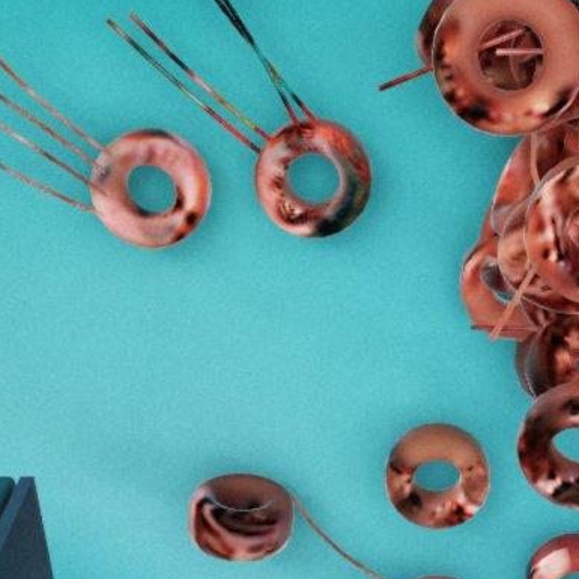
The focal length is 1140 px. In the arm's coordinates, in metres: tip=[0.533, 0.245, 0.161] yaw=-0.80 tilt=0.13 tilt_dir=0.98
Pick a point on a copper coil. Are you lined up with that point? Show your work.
Copper coil: at (286, 146)
Spot straight below the gripper: (383, 288)
Offset right in the picture ≈ -0.021 m
Offset up in the picture ≈ 0.037 m
Picture right, in the arm's axes = (cos(yaw), sin(yaw)) = (cos(-0.80), sin(-0.80)) = (0.697, -0.717)
Picture up, in the arm's axes = (-sin(yaw), cos(yaw)) = (0.717, 0.697)
Move = offset right × picture right + offset up × picture up = -0.021 × (0.697, -0.717) + 0.037 × (0.717, 0.697) = (0.012, 0.041) m
Goal = tip + move = (0.533, 0.245) + (0.012, 0.041) = (0.545, 0.286) m
Distance to move = √(0.012² + 0.041²) = 0.043 m
Lined up (within 0.02 m)? 0.043 ≥ 0.02, so no
